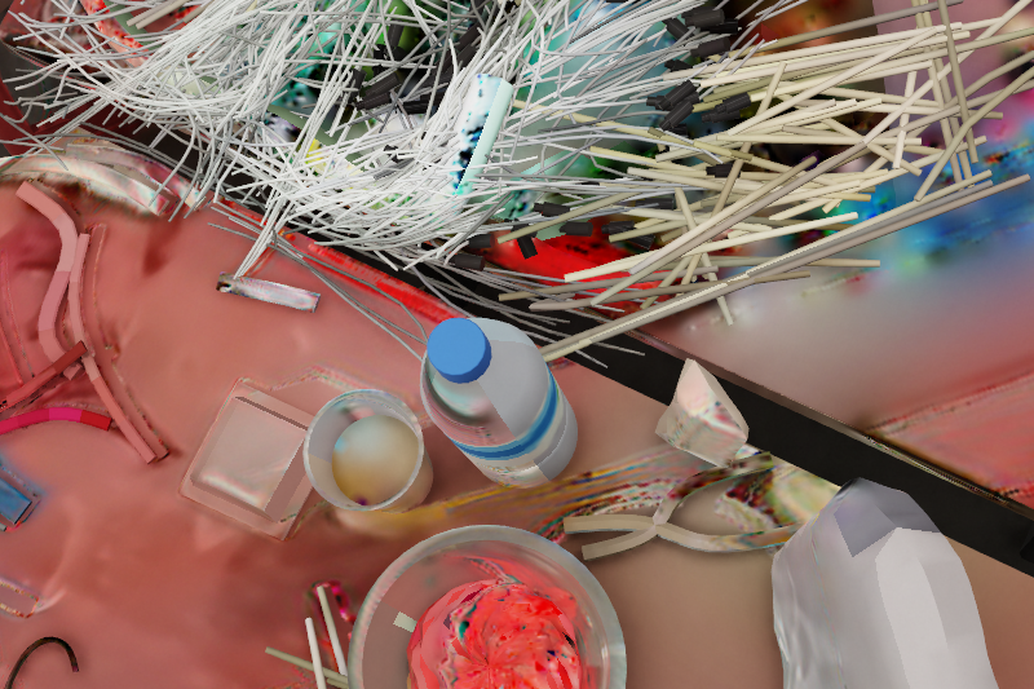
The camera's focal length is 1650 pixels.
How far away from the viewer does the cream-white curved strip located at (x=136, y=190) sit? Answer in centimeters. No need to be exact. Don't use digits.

One hundred twelve centimetres.

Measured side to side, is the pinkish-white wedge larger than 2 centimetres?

Yes.

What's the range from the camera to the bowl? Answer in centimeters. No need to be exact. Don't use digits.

Ninety-eight centimetres.

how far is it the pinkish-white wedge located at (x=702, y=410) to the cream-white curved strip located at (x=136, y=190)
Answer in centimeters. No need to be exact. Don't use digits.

Forty-two centimetres.

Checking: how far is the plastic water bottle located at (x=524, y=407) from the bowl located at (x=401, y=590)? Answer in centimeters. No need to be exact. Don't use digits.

Eighteen centimetres.

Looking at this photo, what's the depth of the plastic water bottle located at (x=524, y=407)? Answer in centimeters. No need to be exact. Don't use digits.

Eighty-six centimetres.

